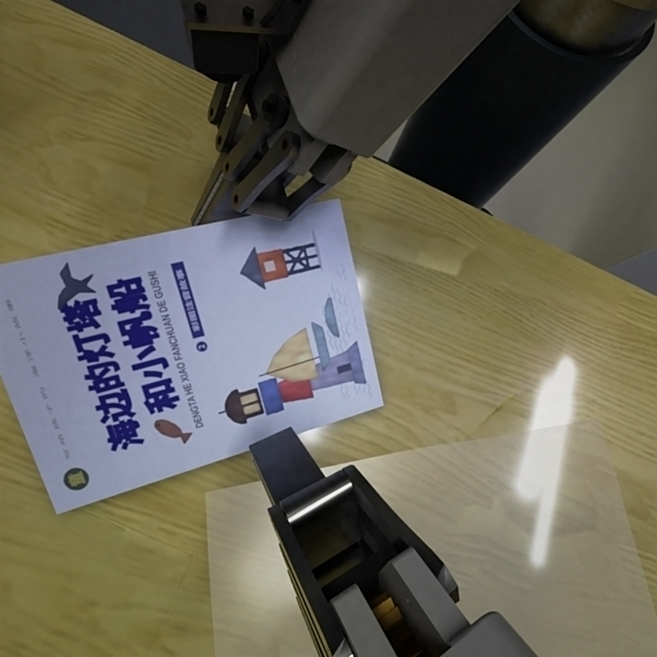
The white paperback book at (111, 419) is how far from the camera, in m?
approx. 0.217 m

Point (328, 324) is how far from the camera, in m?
approx. 0.243 m

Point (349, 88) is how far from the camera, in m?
approx. 0.122 m

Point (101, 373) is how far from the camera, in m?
approx. 0.213 m

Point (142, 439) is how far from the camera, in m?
approx. 0.222 m

